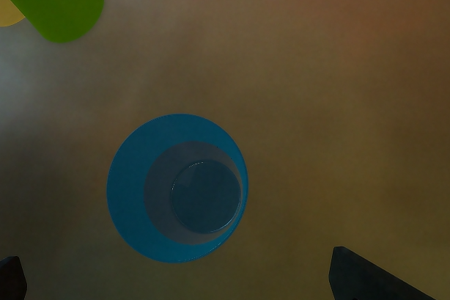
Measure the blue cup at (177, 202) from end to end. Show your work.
Physical size ≈ 8.2 cm
Endpoints: (177, 113), (177, 263)
Apparent size = 263 - 113 = 150 px
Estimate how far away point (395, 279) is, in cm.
8.1
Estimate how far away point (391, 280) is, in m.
0.080
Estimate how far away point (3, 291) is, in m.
0.096
